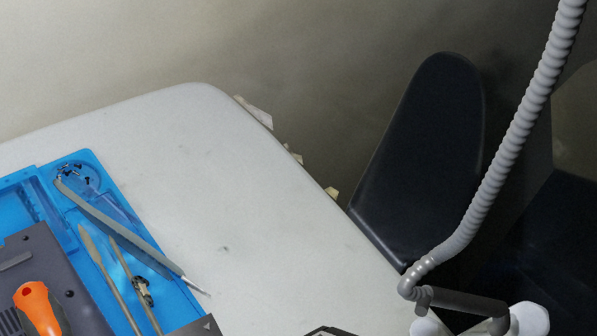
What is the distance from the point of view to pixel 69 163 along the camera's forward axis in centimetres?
61.0

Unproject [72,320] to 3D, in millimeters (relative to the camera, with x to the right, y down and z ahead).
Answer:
(-149, 101, 513)

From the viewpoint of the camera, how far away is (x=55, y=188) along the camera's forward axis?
0.59 meters

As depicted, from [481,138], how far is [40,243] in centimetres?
41.0

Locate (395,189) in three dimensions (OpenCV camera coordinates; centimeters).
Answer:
(8.3, 1.8, 68.5)

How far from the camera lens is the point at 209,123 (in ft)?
2.19

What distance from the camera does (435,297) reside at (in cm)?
49.1

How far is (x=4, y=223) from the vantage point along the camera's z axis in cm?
56.9

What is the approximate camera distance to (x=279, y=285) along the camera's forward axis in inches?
23.04

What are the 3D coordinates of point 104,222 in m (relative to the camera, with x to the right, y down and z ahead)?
(-0.144, 0.040, 0.577)

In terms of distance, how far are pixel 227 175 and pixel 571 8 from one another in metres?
0.38

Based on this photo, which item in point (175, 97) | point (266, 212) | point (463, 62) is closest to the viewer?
point (266, 212)

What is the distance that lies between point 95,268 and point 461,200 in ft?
1.04

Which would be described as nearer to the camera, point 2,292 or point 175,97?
point 2,292

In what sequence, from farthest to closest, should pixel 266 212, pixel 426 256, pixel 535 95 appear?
pixel 266 212 > pixel 426 256 > pixel 535 95

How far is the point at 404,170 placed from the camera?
0.70 meters

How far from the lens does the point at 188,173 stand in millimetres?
631

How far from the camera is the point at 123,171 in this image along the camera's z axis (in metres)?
0.62

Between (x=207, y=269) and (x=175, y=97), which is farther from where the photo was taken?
(x=175, y=97)

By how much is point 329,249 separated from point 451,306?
0.13 meters

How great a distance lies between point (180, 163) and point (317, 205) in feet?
0.38

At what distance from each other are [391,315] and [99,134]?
274mm

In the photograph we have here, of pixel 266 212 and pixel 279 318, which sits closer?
pixel 279 318
